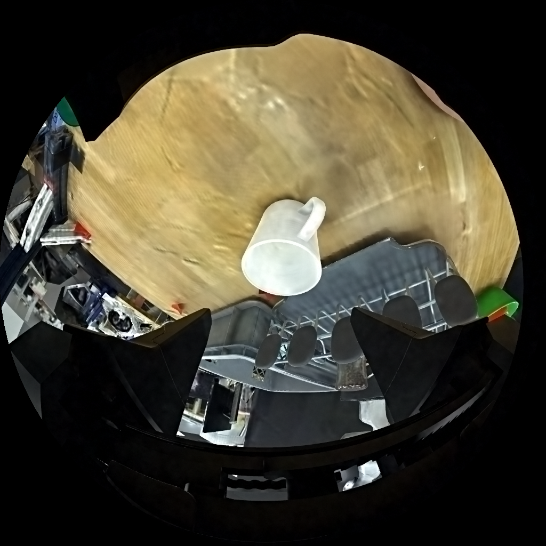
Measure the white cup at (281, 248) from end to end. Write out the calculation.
Physical span ≈ 10.2 cm
Edges: (279, 295), (285, 199)
Apparent span = √((285 - 279)² + (295 - 199)²) = 96 px
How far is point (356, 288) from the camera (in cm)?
25.9
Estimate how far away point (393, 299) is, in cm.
16.9
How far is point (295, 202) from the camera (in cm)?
19.2
